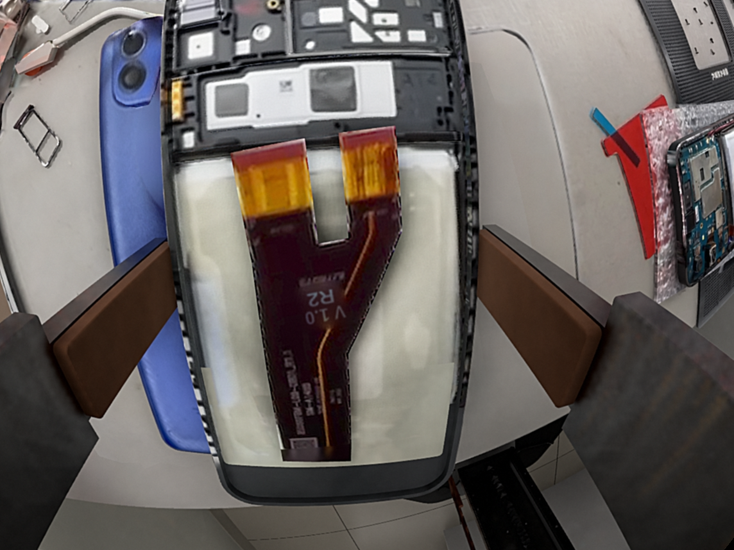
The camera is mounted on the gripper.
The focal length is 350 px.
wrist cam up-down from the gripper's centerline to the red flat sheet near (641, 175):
23 millimeters up
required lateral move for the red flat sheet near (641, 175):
right
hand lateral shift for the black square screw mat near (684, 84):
188 millimeters right
